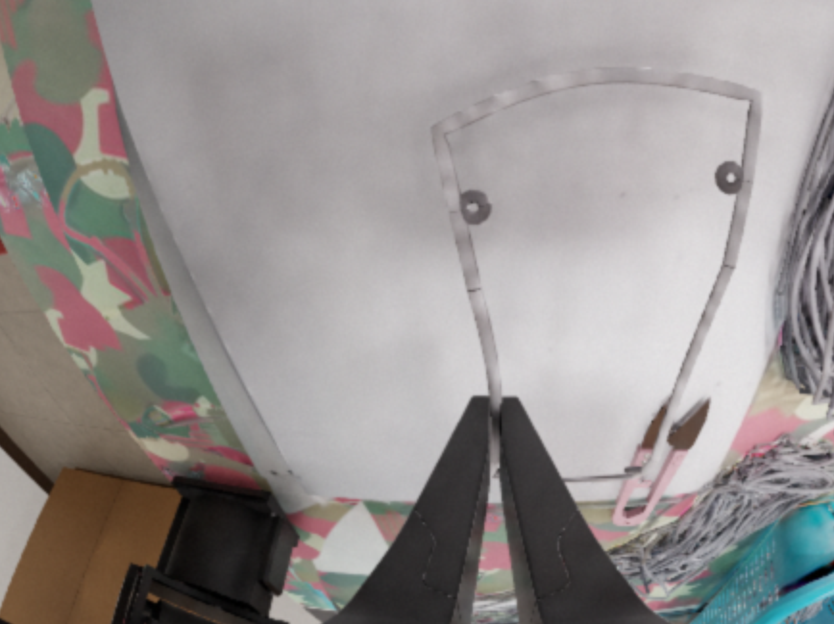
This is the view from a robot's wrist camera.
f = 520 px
How far in the gripper's pointing direction does the pink snips near x=686, y=436 lie beyond the fingertips? A rough figure will do. Reply in plain English.
Moving straight along its axis, the tool tip reaches the level of the pink snips near x=686, y=436 after 5 cm.
The pink snips near x=686, y=436 sideways from the fingers: how far? A rough figure will do. Reply in plain English.
The off-center distance of the pink snips near x=686, y=436 from the gripper centerline is 8 cm right.
